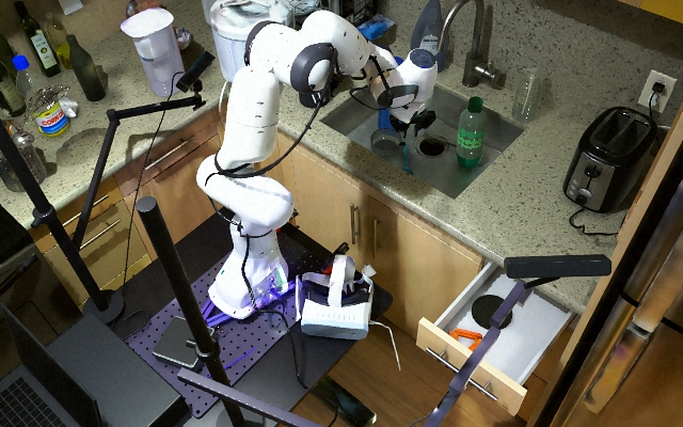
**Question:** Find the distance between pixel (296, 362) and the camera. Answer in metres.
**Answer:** ~1.50 metres

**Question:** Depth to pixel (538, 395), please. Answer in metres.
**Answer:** ~1.93 metres

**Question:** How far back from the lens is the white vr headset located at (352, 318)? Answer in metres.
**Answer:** ~1.54 metres

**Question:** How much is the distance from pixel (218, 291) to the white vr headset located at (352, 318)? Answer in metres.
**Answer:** ~0.36 metres

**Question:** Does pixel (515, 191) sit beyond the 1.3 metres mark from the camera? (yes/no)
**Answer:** Yes

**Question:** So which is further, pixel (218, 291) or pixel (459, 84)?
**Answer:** Pixel (459, 84)

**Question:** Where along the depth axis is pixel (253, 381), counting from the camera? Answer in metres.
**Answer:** ~1.53 metres

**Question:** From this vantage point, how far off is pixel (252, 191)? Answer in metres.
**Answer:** ~1.36 metres

